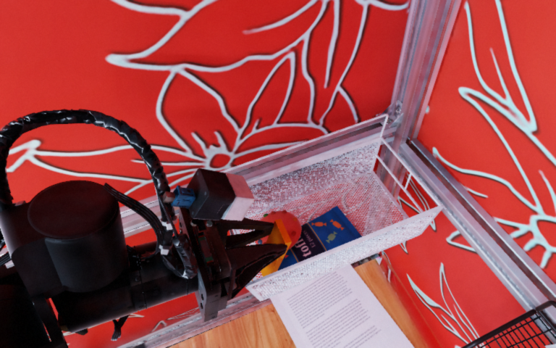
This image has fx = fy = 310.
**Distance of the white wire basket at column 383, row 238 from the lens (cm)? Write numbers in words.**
Thirty-nine centimetres

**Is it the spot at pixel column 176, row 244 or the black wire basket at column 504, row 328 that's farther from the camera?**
The black wire basket at column 504, row 328

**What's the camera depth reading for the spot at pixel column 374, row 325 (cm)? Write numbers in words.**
Sixty-eight centimetres

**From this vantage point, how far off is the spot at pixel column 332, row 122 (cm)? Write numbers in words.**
Forty-four centimetres

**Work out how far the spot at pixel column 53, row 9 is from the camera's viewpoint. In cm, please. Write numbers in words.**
Twenty-four centimetres

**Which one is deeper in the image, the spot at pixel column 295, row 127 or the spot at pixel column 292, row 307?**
The spot at pixel column 292, row 307

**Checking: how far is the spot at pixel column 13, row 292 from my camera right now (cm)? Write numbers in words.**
Twenty-four centimetres

